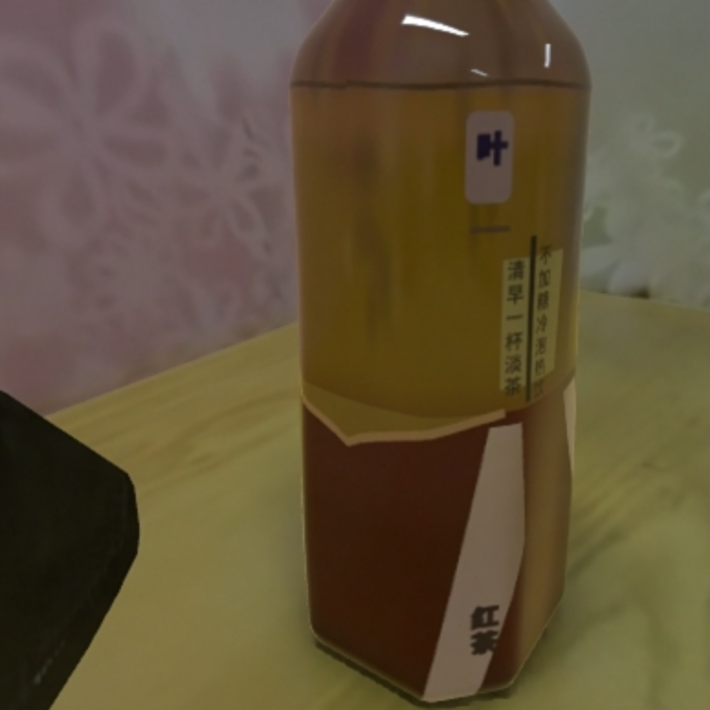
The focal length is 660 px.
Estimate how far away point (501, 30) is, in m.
0.115
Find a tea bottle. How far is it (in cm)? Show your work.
Position in the image: (443, 441)
Endpoints: (297, 289), (579, 289)
Apparent span = 579 - 297 = 282 px
True span ≈ 6.0 cm
Depth = focal length · true span / apparent span = 660 · 6.0 / 282 = 14.0 cm
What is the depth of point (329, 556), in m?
0.151
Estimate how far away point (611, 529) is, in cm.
20.8
